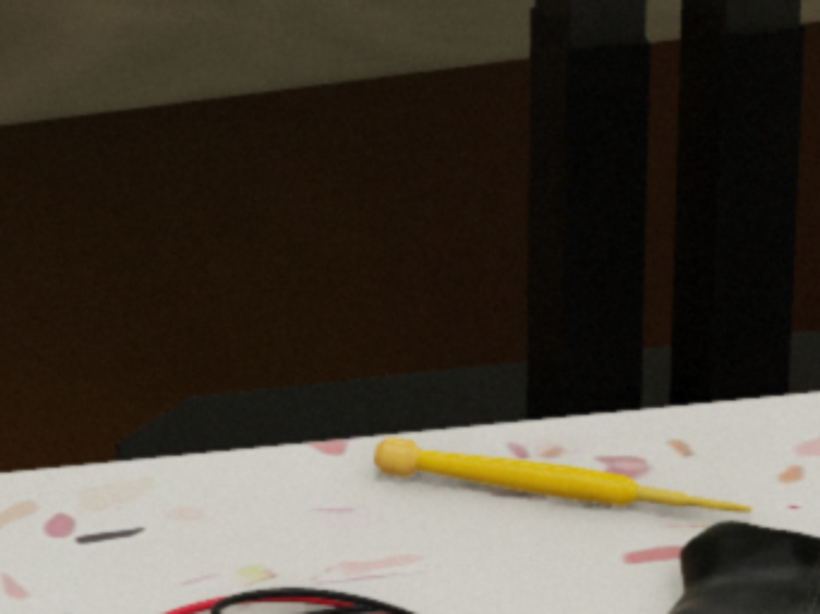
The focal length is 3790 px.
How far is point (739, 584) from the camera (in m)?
1.259
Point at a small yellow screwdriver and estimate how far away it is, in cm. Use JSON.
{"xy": [603, 485], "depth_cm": 135.0}
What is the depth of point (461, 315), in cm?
335.5
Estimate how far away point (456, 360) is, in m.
3.267
